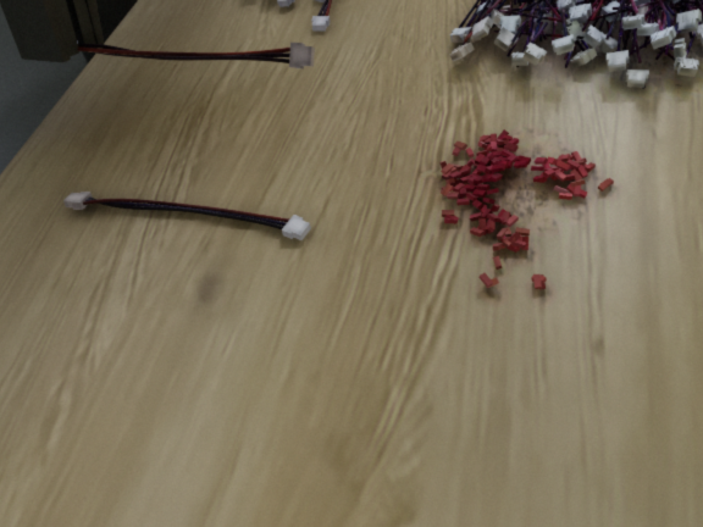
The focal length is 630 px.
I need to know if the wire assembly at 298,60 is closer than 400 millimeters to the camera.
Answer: yes
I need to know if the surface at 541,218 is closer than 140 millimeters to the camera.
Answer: no
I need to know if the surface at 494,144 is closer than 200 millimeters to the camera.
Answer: no
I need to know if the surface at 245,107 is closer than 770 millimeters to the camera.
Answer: yes
